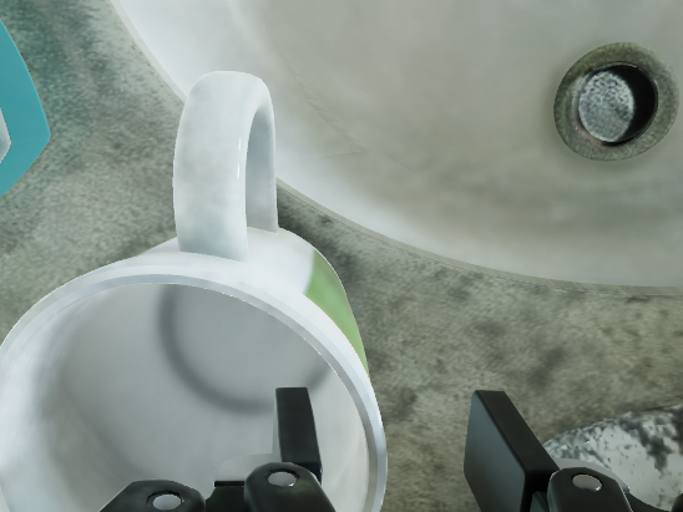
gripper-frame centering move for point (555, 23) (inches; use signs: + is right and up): (4.7, 3.8)
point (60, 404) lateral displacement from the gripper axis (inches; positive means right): -3.2
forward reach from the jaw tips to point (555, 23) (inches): 9.3
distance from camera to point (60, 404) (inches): 7.8
